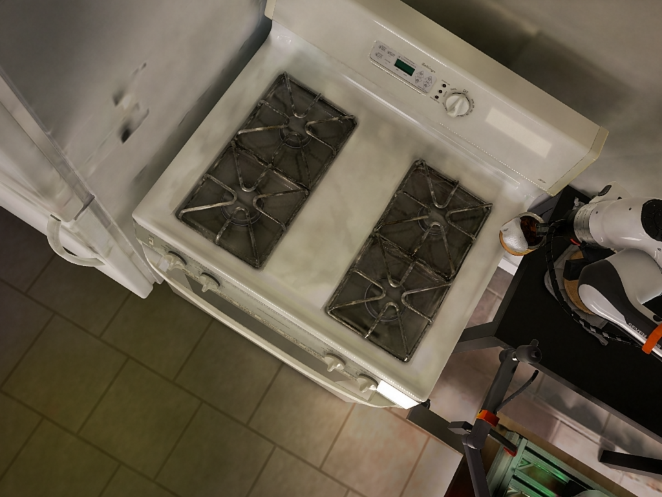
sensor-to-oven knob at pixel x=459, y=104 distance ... 1.17m
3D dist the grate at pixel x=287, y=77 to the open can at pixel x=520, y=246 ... 0.66m
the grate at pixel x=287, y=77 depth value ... 1.34m
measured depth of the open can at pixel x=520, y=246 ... 1.23m
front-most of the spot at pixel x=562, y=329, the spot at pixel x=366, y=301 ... the spot at pixel x=366, y=301
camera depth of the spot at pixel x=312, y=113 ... 1.39m
